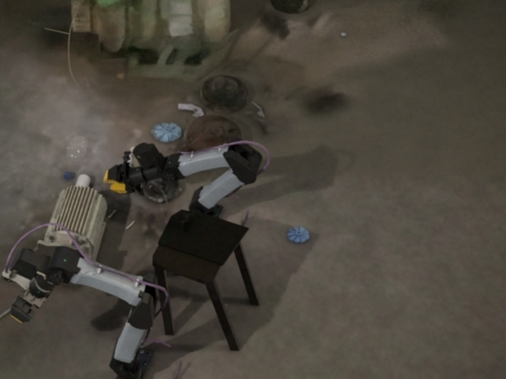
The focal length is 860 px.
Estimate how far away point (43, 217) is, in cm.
289.1
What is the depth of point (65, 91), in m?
3.33
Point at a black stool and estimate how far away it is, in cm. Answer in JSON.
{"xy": [185, 238], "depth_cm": 247.4}
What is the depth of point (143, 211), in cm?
293.4
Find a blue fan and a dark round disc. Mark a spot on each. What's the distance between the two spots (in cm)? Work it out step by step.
Blue fan: pixel (167, 135), depth ≈ 319.3 cm
Dark round disc: pixel (227, 88), depth ≈ 332.4 cm
Offset across the image ≈ 29.1 cm
Depth offset = 332.4 − 319.3 = 13.1 cm
Total distance = √(offset across the image² + depth offset²) = √(29.1² + 13.1²) = 31.9 cm
